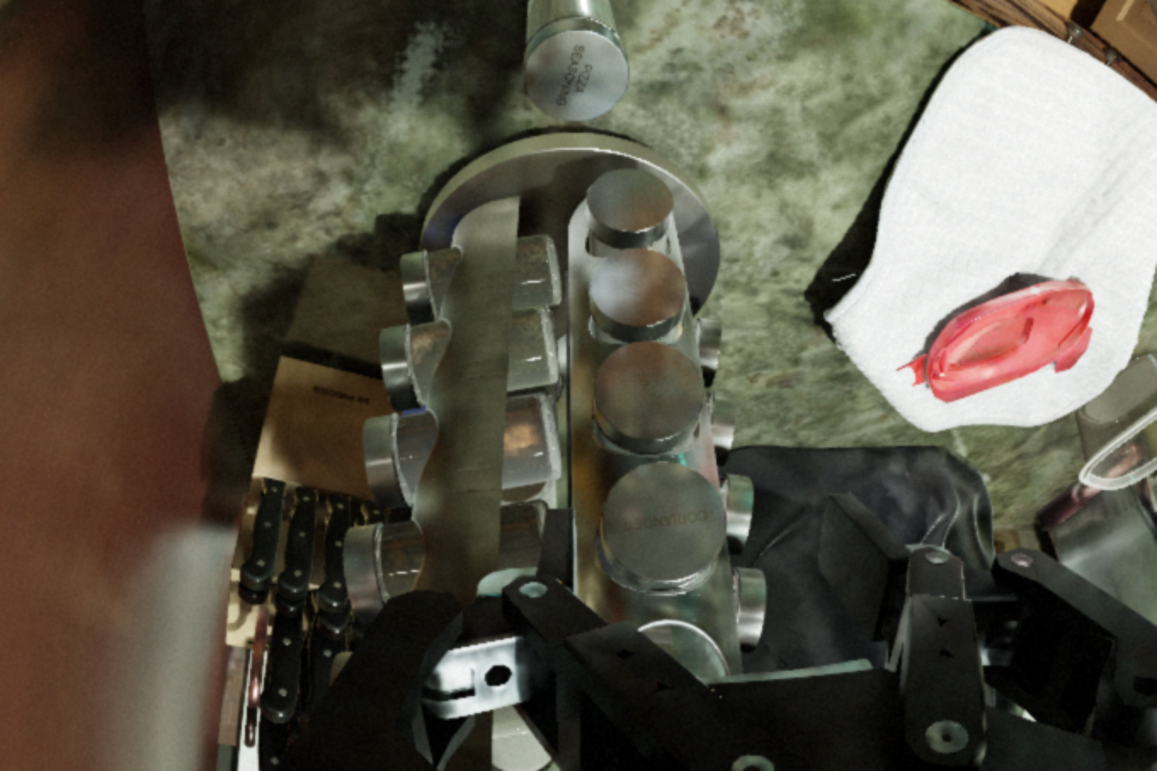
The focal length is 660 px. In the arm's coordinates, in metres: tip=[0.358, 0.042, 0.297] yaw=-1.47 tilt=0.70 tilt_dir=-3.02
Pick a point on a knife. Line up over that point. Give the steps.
Knife: pixel (290, 628)
Spot straight below the gripper: (610, 60)
Offset right in the picture ~ -0.212 m
Offset up in the picture ~ -0.237 m
Picture right, in the arm's axes = (cos(yaw), sin(yaw)) = (cos(-1.47), sin(-1.47)) = (0.101, -0.995)
Picture up, in the arm's axes = (-sin(yaw), cos(yaw)) = (0.995, 0.101)
Move = offset right * picture right + offset up * picture up = -0.212 * (0.101, -0.995) + (-0.237) * (0.995, 0.101) = (-0.257, 0.187) m
Goal = tip + move = (0.358, 0.042) + (-0.257, 0.187) = (0.101, 0.229) m
Length of the move = sqrt((-0.257)**2 + 0.187**2) = 0.318 m
Already lined up (within 0.02 m)? 0.318 >= 0.02, so no
